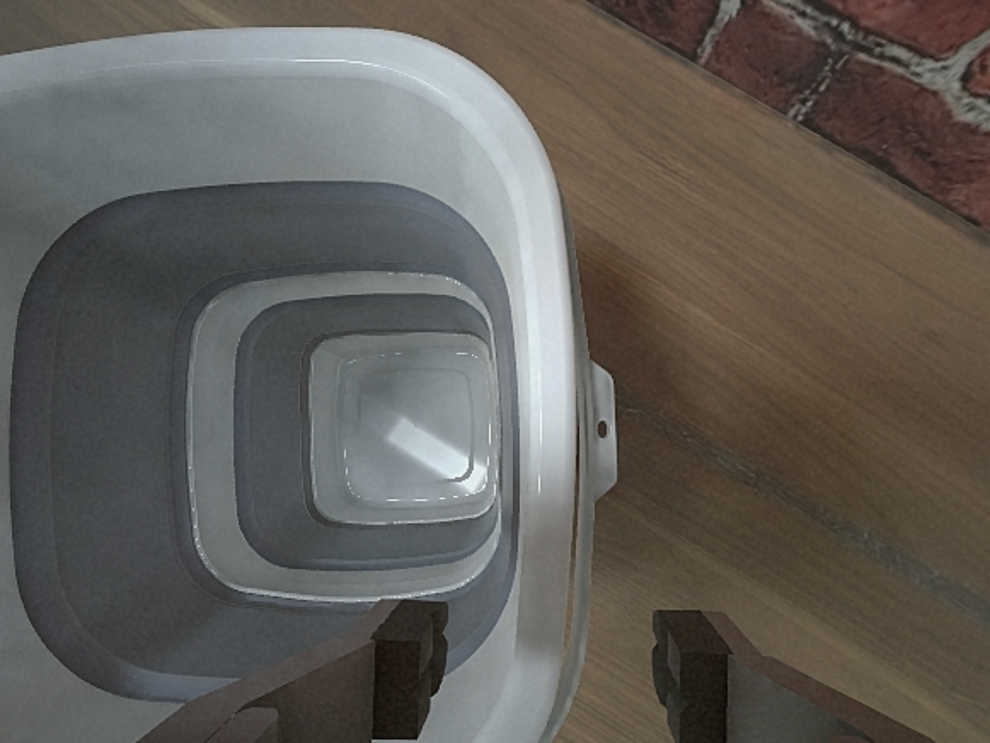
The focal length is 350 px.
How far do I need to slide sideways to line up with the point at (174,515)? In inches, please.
7.9 left
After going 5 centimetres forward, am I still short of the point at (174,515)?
yes
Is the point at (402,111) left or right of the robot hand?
left
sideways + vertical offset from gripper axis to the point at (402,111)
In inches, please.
1.8 left, 5.7 up
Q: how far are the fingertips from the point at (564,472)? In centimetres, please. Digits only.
3.7
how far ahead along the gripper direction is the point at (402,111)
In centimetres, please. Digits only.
2.2
